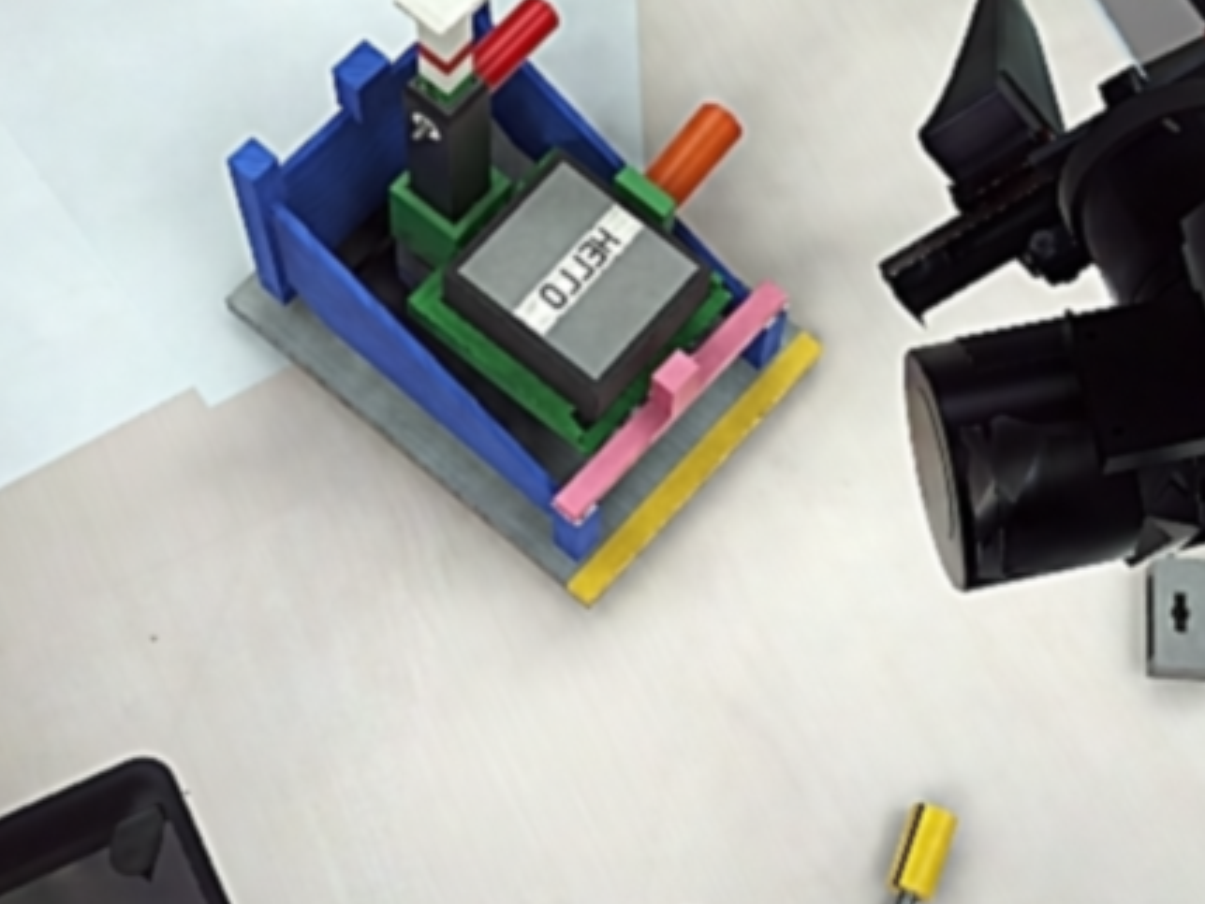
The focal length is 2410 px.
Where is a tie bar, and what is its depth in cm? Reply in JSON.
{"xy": [692, 383], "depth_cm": 82.4}
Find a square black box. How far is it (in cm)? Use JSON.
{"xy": [582, 315], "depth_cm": 81.0}
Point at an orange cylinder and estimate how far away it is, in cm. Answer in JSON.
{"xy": [675, 178], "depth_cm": 84.0}
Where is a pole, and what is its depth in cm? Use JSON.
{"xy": [448, 57], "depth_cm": 73.4}
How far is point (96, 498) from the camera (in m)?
0.859
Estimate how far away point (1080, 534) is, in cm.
56.5
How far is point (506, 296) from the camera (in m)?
0.809
